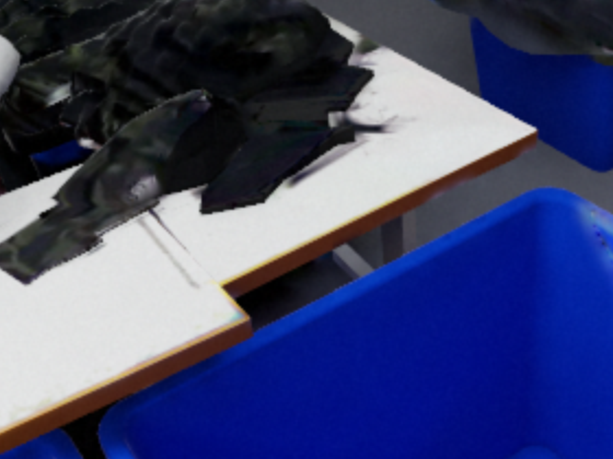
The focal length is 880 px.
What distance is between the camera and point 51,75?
6.736 feet

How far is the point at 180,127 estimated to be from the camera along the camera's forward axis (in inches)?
66.54

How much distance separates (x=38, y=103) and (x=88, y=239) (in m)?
0.575

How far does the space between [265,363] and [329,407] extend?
0.667 ft

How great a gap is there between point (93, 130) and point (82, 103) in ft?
0.390

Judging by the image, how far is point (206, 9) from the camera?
211.6cm

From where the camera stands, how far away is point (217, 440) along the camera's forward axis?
1597 mm

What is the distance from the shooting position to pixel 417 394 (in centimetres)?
184.1

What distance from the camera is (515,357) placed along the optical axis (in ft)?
6.451

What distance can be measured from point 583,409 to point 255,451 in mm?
748

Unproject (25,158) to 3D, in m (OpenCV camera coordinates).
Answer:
(-0.742, -0.187, 2.270)

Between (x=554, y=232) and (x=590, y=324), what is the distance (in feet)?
0.654

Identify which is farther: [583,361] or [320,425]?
[583,361]

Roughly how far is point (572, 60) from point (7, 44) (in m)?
1.786

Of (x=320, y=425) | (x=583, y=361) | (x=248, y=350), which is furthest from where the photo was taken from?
(x=583, y=361)

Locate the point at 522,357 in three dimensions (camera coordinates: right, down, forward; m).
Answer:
(0.462, 0.275, 1.979)

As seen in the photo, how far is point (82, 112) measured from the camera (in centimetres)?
193.7

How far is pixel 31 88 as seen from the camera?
79.77 inches

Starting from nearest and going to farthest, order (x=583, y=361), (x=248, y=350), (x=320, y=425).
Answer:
(x=248, y=350), (x=320, y=425), (x=583, y=361)

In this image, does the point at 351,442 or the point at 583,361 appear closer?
the point at 351,442

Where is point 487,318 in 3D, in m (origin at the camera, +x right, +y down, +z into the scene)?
(0.366, 0.180, 1.861)

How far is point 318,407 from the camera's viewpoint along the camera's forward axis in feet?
5.584

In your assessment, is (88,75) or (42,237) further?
(88,75)
